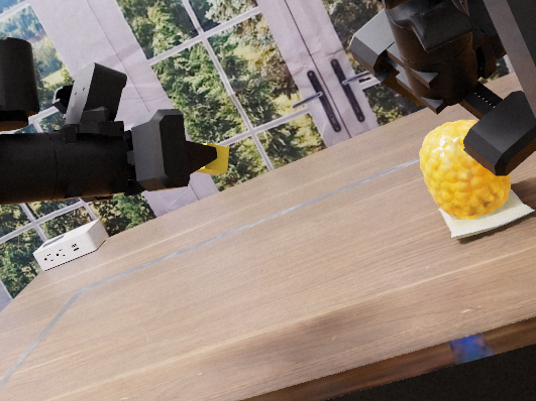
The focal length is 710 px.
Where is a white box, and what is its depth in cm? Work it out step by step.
Position in the image: (86, 241)
Edges: (36, 260), (105, 231)
Size in pixels = √((105 - 36)² + (260 - 231)²) = 75 px
True size ≈ 15.5 cm
Depth = focal length × true size / size in pixels = 710 × 15.5 / 75 = 146.7 cm
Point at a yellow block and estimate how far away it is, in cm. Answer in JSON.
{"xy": [212, 169], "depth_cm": 65.7}
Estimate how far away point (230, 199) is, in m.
1.306
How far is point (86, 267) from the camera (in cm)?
135.3
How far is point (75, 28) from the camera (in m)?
1.342
